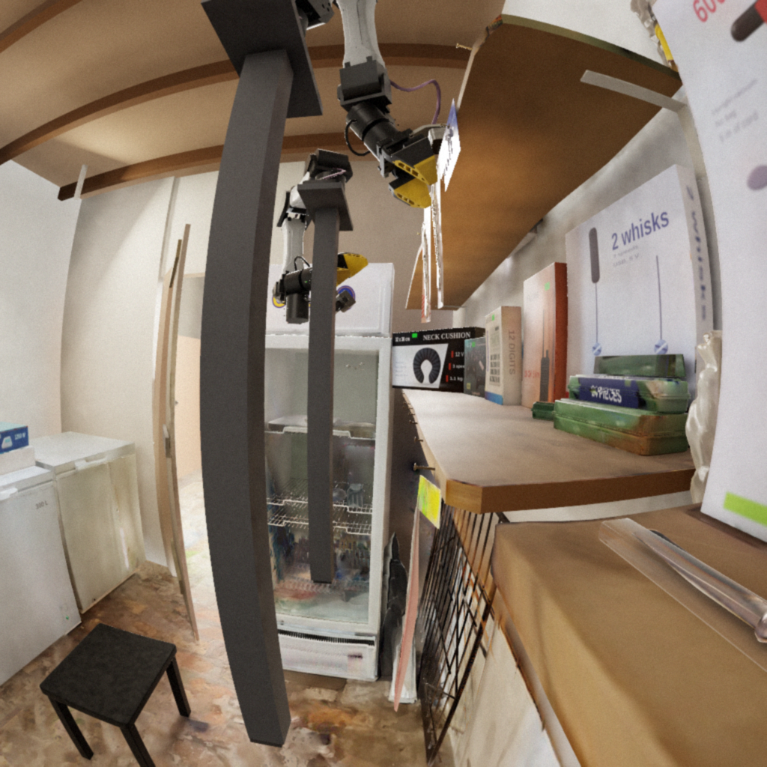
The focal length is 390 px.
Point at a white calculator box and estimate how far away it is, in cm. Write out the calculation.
Pixel: (507, 337)
Edge pixels: (503, 306), (503, 405)
Apparent size = 405 − 306 = 99 px
Physical size ≈ 19.4 cm
Distance from the camera = focal length × physical size ÷ apparent size = 390 × 19.4 ÷ 99 = 76.4 cm
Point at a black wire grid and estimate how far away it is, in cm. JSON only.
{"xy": [473, 655], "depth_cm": 88.2}
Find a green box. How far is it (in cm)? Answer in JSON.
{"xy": [668, 394], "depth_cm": 27.5}
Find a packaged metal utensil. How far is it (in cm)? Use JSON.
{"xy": [655, 562], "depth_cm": 9.3}
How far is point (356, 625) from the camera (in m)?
1.32
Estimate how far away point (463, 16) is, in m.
0.93
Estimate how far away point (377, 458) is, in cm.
130.8
